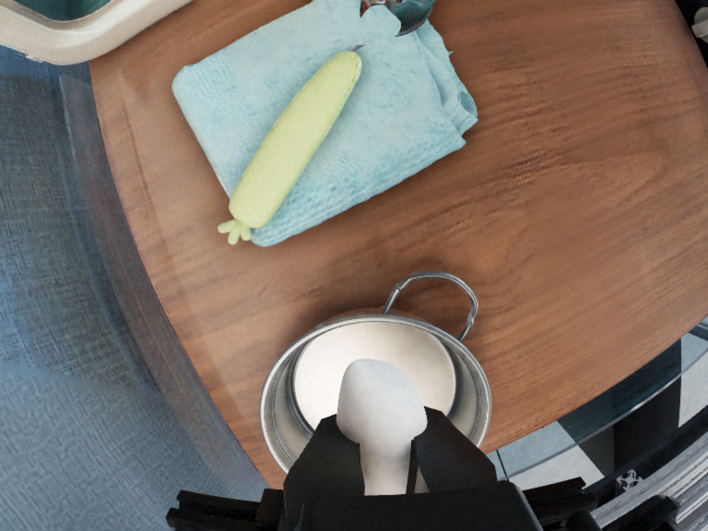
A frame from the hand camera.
Distance from the spoon at <256, 197> to the point at <690, 217>? Roughly is fine.
Answer: 25 centimetres
From this vantage point, how far off is the spoon at <256, 197>? Roughly is fine.
Answer: 14 centimetres
Which of these is closer to the viewer: the point at <651, 185> or the point at <632, 523>?
Answer: the point at <651, 185>
Say the depth of the point at <525, 365>. Roughly is fine.
Answer: 17 centimetres
How much is the distance from the point at <139, 430> to the point at <525, 365>? Roughly is fine.
Answer: 24 centimetres
Depth reading at the point at <690, 217>? Roughly is fine.
Answer: 15 centimetres
Please determine how far apart the point at <97, 445> and the point at <651, 185> are. Roughly is fine.
Answer: 35 centimetres
